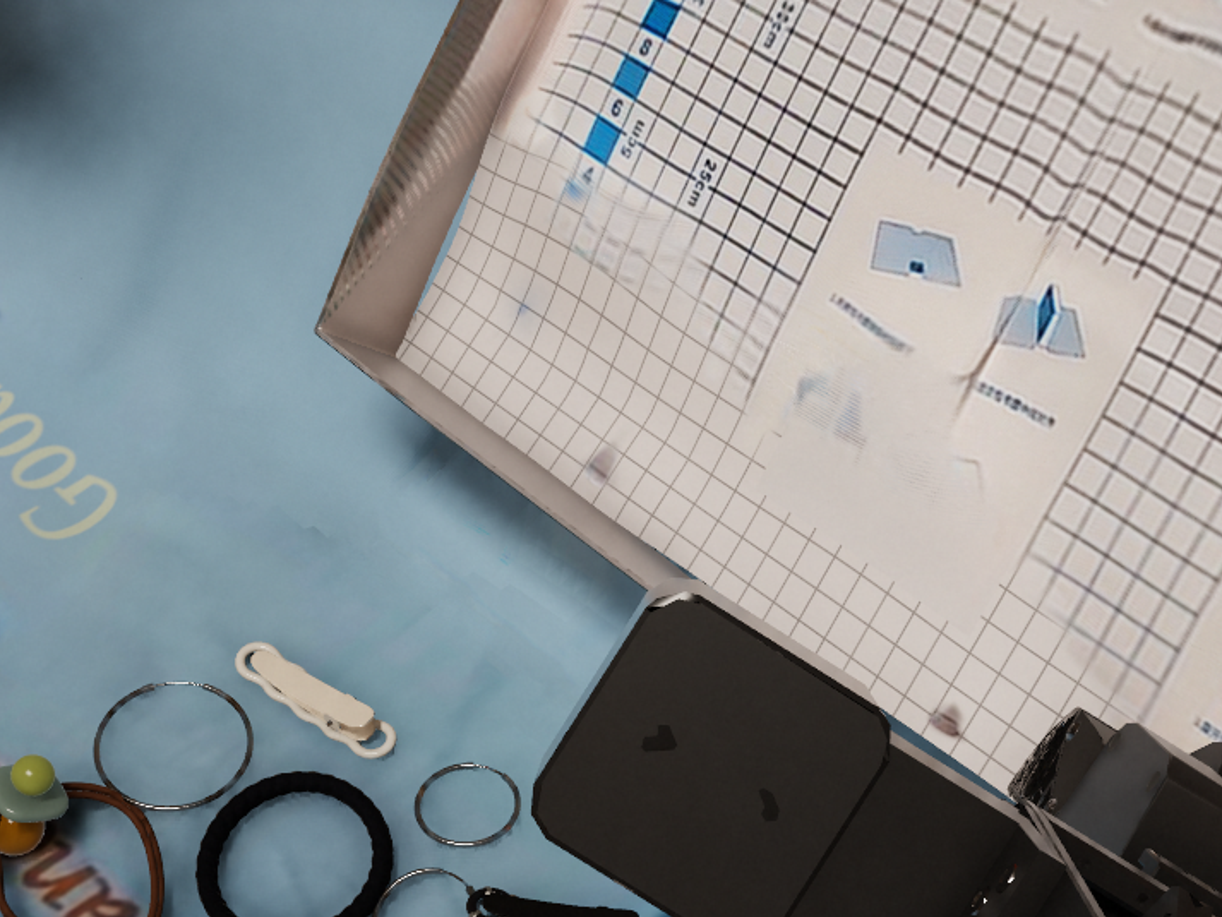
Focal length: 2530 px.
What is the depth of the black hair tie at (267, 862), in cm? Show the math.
Real size ≈ 5.5 cm
Endpoints: (197, 862), (394, 862)
Size in pixels = 394 − 197 = 197 px
Depth = focal length × real size ÷ size in pixels = 2530 × 5.5 ÷ 197 = 70.6 cm
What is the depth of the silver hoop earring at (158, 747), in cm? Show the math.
Real size ≈ 4.6 cm
Endpoints: (92, 747), (253, 747)
Size in pixels = 253 − 92 = 161 px
Depth = focal length × real size ÷ size in pixels = 2530 × 4.6 ÷ 161 = 72.3 cm
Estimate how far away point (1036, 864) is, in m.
0.390
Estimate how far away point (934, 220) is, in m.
0.672
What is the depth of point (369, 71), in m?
0.861
